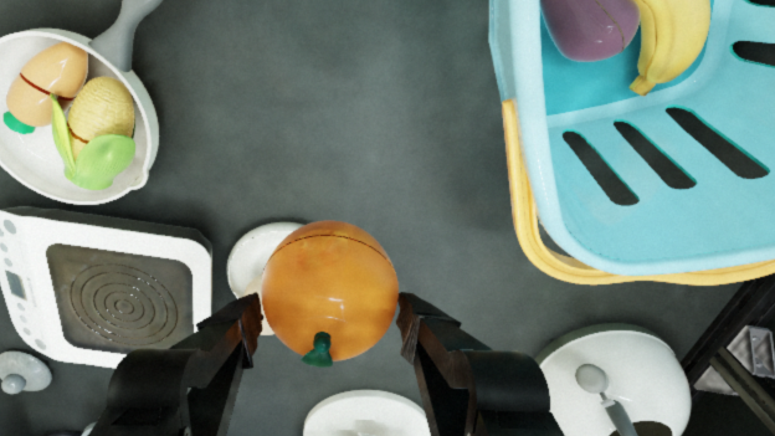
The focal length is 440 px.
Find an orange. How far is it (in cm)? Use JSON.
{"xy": [359, 287], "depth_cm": 16.6}
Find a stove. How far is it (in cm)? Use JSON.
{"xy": [87, 318], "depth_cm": 37.1}
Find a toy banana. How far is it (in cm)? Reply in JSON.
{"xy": [665, 37], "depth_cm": 25.0}
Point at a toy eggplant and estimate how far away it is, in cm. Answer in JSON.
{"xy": [583, 18], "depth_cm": 23.8}
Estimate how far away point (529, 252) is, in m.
0.212
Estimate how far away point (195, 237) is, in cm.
33.6
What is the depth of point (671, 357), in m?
0.370
